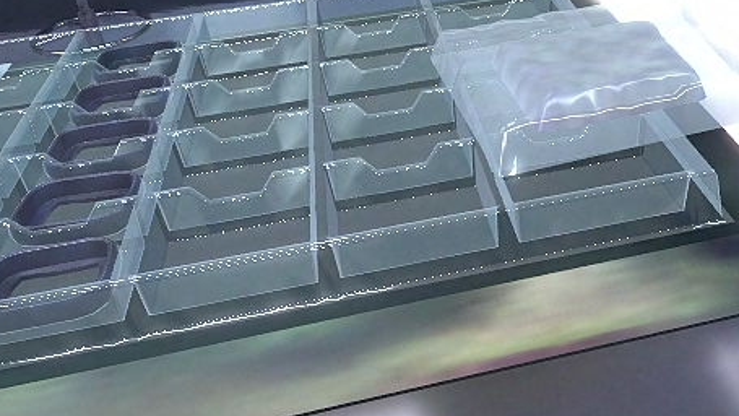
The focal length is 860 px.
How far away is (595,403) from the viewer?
0.28 meters

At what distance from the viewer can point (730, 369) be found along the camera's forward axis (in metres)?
0.28

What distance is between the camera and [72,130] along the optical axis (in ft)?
1.60

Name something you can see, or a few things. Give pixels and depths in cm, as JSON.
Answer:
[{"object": "clear compartment tray", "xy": [260, 148], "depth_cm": 44.4}]

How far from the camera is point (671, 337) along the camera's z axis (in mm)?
293

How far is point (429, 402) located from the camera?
292 mm
